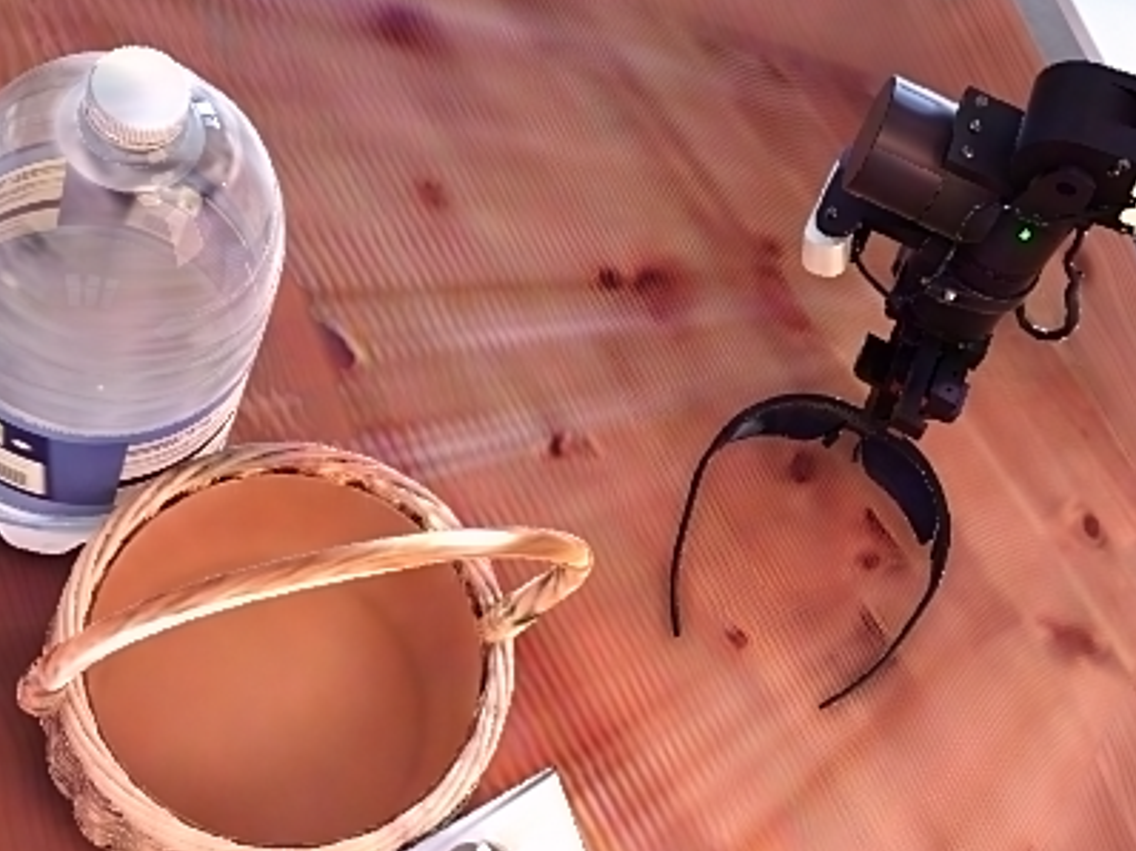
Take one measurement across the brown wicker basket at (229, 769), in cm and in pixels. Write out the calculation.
Physical size ≈ 20.4 cm
Opposite edges: (74, 567), (481, 771)
Apparent size = √((481 - 74)² + (771 - 567)²) = 455 px
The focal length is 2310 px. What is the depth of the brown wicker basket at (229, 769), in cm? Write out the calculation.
Distance from the camera = focal length · physical size / apparent size = 2310 · 20.4 / 455 = 103.6 cm
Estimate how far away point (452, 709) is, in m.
1.148
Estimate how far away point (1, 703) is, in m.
1.106
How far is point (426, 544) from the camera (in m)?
0.962
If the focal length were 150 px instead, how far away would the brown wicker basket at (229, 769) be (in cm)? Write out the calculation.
Distance from the camera = focal length · physical size / apparent size = 150 · 20.4 / 455 = 6.7 cm
